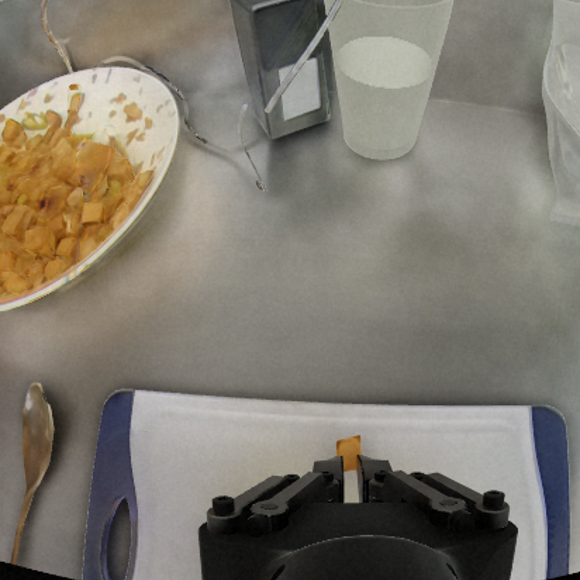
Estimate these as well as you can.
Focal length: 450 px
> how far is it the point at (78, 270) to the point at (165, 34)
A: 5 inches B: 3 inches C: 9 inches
C
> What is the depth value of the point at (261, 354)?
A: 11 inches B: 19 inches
A
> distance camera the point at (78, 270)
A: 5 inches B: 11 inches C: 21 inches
B
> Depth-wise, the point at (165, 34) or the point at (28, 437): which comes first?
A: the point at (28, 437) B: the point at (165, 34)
A
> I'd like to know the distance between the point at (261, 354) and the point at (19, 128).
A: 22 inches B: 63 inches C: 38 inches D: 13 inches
D
